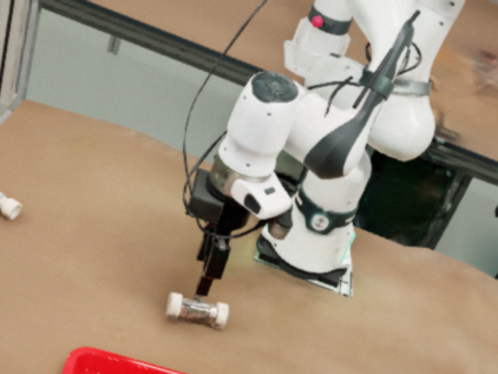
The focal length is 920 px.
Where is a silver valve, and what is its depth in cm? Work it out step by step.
Location: (195, 308)
Endpoints: (167, 302), (227, 315)
Apparent span = √((227 - 167)² + (315 - 302)²) = 61 px
Real span ≈ 10.9 cm
Distance from the camera = focal length · real span / apparent span = 920 · 10.9 / 61 = 164.4 cm
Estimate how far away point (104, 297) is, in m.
1.581
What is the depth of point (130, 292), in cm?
161.3
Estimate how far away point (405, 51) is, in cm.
135.5
